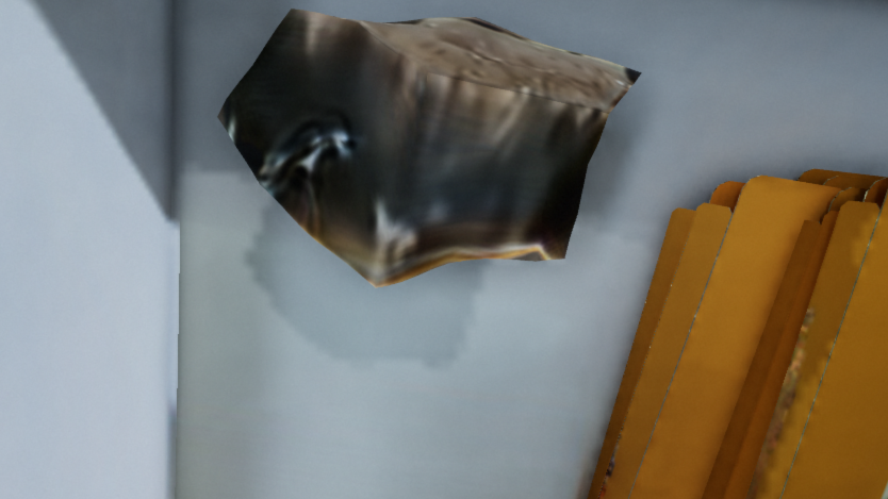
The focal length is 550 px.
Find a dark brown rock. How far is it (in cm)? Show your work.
Location: (434, 163)
Edges: (234, 89), (580, 203)
Size in the image = √((580 - 234)² + (203 - 89)²) = 364 px
Real size ≈ 6.3 cm
Distance = focal length · real size / size in the image = 550 · 6.3 / 364 = 9.5 cm
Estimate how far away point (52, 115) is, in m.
0.103
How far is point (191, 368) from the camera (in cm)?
16.6
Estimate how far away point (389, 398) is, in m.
0.169
